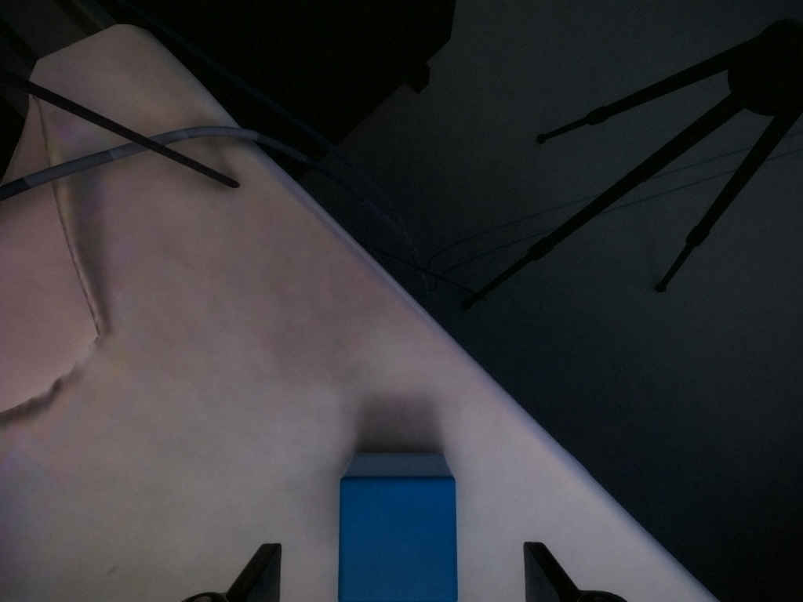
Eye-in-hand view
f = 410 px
the spot at x=154, y=70 left/right of gripper: left
gap fingertips the spot at x=26, y=577 (m): 0.200
remaining stroke from fingertips to the spot at x=221, y=551 (m): 0.065
side shift to align with the spot at x=221, y=551 (m; positive means left): 0.096
the spot at x=154, y=70 vertical displacement from TCP boresight, wrist camera (m; count down as positive): -0.252
